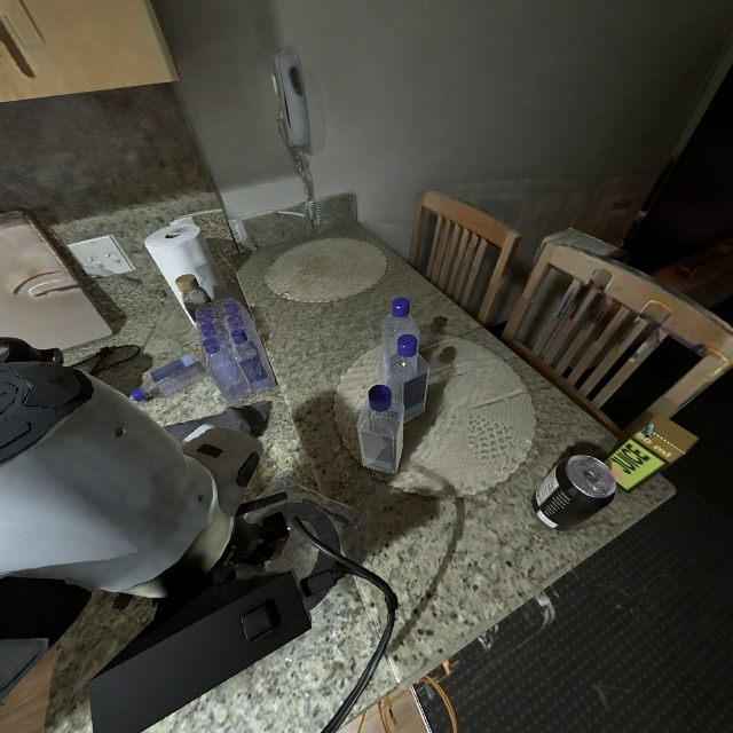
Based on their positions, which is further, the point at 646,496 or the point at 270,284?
the point at 270,284

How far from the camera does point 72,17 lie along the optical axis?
48.2 centimetres

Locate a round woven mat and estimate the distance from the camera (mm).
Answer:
[320, 262], 1016 mm

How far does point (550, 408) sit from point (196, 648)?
2.007 ft

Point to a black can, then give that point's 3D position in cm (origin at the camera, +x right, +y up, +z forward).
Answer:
(584, 478), at (26.9, -13.8, 38.6)

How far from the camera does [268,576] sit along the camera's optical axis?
226 mm

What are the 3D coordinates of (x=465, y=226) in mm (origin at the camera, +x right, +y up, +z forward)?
(330, 467, 1042)

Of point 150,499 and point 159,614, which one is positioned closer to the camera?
point 150,499

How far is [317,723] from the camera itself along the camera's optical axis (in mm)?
419

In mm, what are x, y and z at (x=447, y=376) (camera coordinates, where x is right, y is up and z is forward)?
(170, -20, 658)

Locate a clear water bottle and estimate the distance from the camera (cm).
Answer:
[384,427], 42.6 cm

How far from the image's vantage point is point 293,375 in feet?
2.277

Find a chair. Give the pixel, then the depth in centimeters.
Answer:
(694,317), 61.3 centimeters

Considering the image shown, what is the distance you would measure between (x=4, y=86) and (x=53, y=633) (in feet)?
2.596

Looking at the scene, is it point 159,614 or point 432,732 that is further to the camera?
point 432,732

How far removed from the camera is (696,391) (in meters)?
0.628

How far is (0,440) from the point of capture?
0.377ft

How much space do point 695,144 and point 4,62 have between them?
1865mm

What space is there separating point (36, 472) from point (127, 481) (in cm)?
3.7

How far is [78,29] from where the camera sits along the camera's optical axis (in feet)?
1.610

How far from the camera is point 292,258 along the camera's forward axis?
3.440 ft
